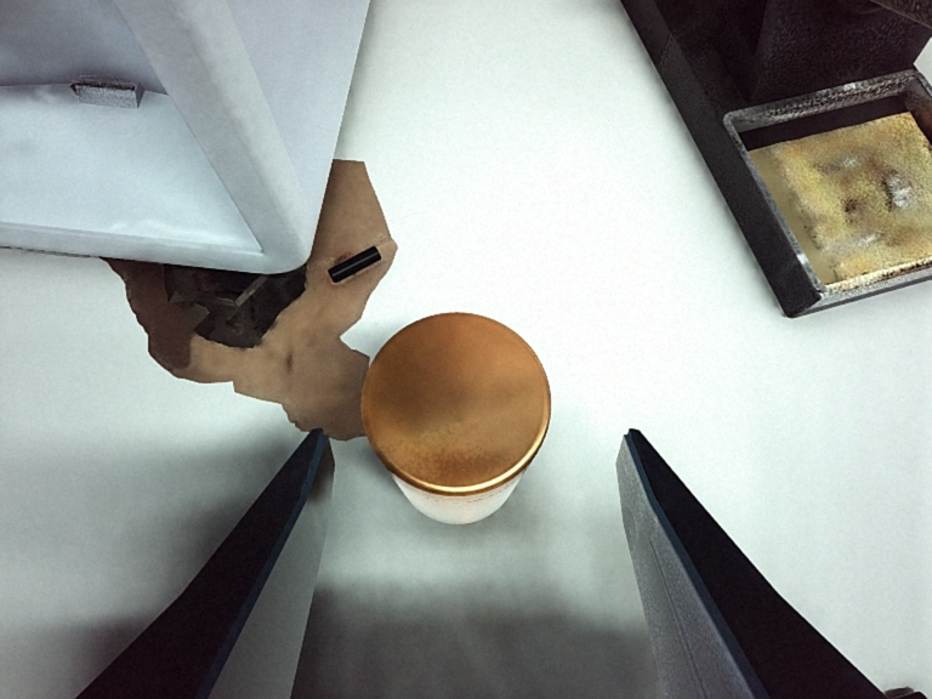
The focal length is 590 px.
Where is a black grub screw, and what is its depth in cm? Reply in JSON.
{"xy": [370, 259], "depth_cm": 17.9}
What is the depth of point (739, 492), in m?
0.160
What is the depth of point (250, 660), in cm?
8.4
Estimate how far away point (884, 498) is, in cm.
16.0
